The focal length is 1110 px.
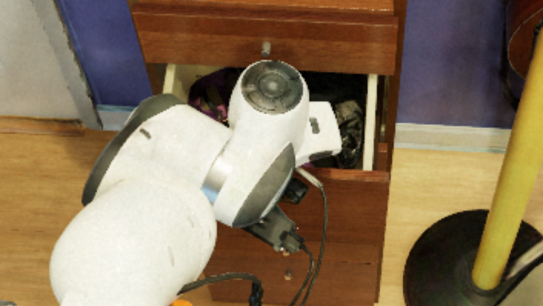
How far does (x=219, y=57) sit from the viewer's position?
5.072ft

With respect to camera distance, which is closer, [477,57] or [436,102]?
[477,57]

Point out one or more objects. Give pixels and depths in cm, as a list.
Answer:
- yellow stanchion post (434, 283): 238.4 cm
- wooden drawer (169, 28): 149.2 cm

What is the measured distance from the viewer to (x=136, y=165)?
1021mm

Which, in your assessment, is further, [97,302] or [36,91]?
[36,91]

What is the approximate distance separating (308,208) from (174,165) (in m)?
0.424

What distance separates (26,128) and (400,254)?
0.919 m

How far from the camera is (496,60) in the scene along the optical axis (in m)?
2.246

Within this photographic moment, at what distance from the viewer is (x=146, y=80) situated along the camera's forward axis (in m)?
2.452

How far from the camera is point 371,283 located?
2.257 m

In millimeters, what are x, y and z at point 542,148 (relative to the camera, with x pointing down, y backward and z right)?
(-7, -1782, 438)

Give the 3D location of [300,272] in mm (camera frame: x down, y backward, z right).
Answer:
(240, -2243, 59)

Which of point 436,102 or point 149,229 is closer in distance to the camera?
point 149,229

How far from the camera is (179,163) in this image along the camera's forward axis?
46.52 inches

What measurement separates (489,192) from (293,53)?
3.690ft

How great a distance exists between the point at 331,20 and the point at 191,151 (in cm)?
35.4

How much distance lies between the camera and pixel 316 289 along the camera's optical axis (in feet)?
7.603

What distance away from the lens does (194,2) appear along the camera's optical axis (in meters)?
1.459
